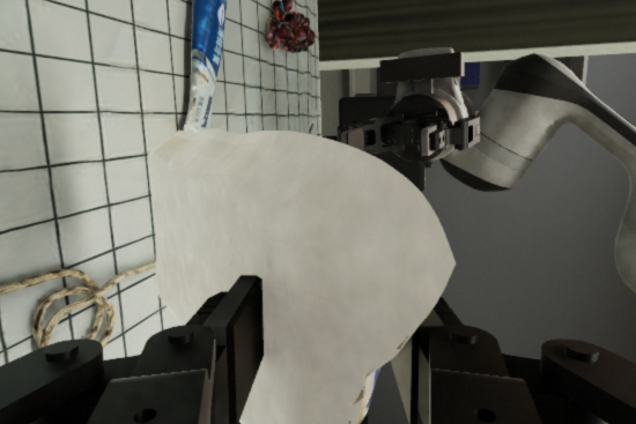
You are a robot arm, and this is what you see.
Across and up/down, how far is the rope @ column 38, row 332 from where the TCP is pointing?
203 millimetres to the left and 82 millimetres down.
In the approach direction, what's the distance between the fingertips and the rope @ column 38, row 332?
166 millimetres.
